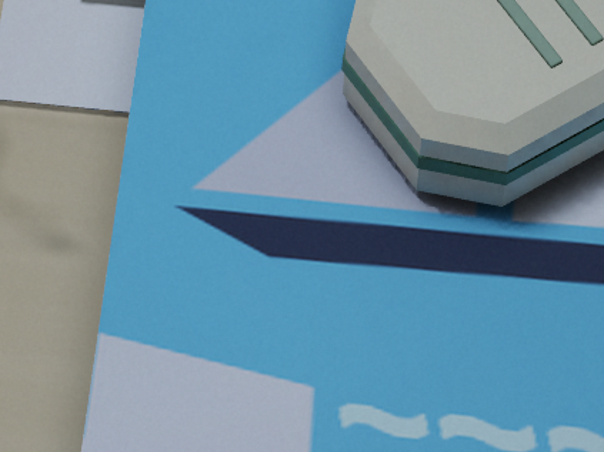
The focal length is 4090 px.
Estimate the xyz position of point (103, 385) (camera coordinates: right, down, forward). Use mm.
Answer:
(-31, 25, 648)

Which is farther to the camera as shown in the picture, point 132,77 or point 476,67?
point 132,77

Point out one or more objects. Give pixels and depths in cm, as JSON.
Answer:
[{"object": "small white case", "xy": [494, 10], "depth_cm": 65.9}]

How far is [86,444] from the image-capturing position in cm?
64.3

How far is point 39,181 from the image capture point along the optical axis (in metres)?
0.697

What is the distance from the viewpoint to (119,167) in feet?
2.292

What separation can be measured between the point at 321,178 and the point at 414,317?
0.030 meters

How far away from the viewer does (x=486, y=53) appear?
0.655 metres

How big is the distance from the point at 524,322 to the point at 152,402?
0.201 feet

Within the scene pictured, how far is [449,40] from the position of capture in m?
0.656

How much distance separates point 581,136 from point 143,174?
0.072 m

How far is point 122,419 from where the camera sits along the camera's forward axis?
2.117ft

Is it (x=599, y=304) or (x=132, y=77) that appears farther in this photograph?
(x=132, y=77)

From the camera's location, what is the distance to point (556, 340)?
65.4 cm

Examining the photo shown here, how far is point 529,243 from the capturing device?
2.176 feet

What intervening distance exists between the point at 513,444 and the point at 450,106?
0.055m

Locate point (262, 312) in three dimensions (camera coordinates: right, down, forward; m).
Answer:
(-0.006, 0.014, 0.655)
